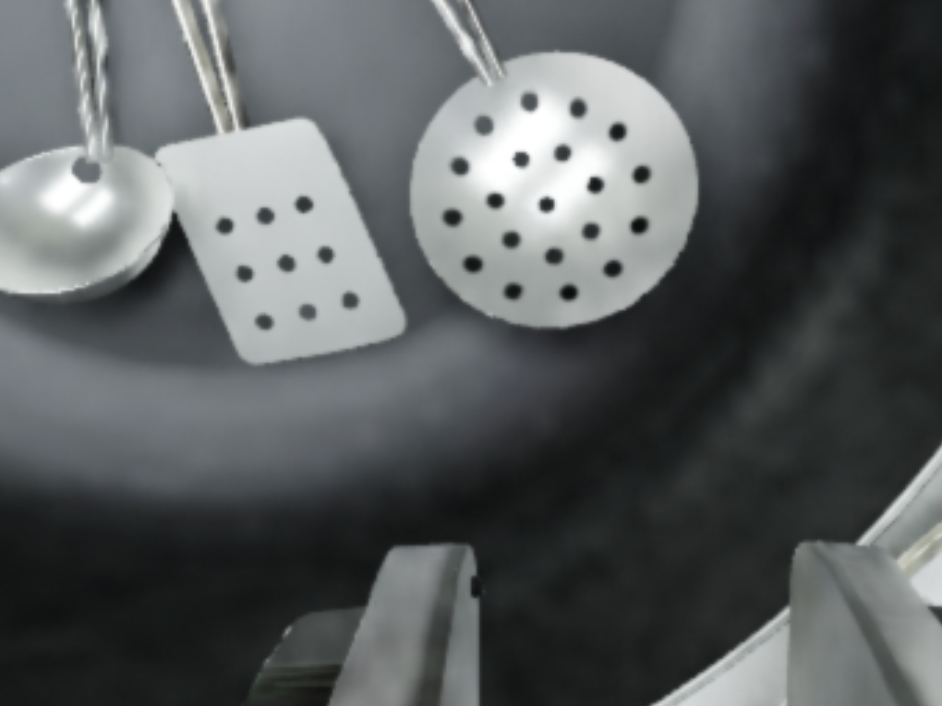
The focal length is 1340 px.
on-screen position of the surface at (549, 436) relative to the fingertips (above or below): above
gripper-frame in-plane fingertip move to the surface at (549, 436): 0.7 cm to the left and 1.8 cm down
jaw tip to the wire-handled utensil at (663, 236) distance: 13.1 cm
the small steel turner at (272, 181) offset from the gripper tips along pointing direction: 13.8 cm
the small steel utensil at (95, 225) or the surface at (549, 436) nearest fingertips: the surface at (549, 436)
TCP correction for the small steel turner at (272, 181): 5.6 cm to the left and 2.7 cm up
